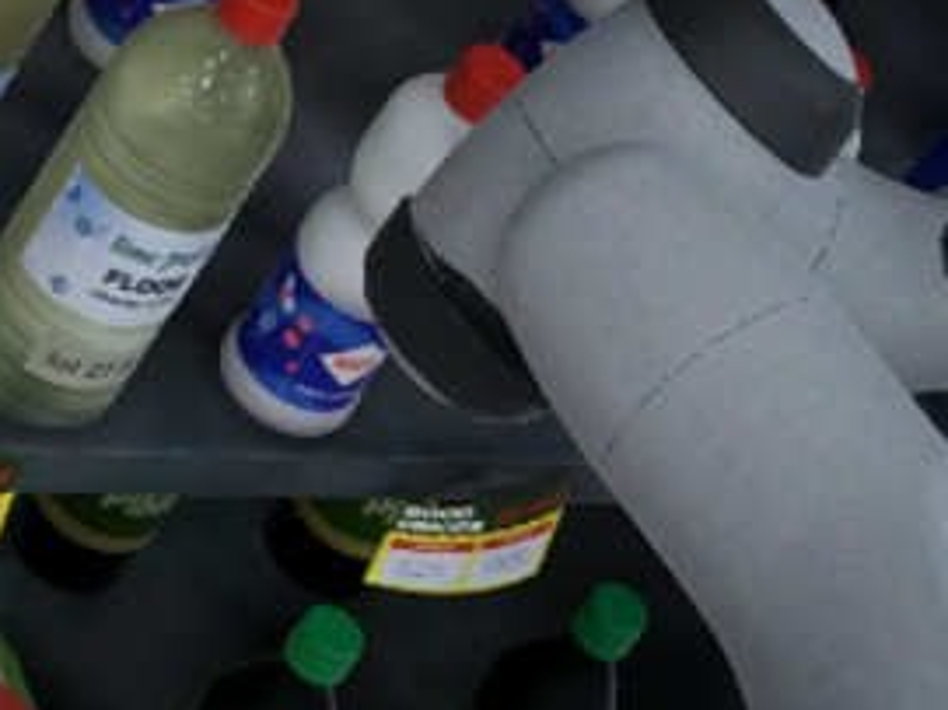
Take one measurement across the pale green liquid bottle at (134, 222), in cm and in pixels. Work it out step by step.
Physical size ≈ 7.9 cm
Opposite edges: (46, 166), (202, 265)
Size in pixels = √((202 - 46)² + (265 - 166)²) = 185 px
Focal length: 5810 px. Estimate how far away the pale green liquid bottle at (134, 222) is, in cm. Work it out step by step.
Depth = focal length × physical size / size in pixels = 5810 × 7.9 / 185 = 248.1 cm
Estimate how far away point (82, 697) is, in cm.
299.9
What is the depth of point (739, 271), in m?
2.156
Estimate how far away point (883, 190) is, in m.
2.434
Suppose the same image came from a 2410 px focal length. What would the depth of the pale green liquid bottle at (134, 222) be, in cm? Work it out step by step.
Depth = focal length × physical size / size in pixels = 2410 × 7.9 / 185 = 102.9 cm
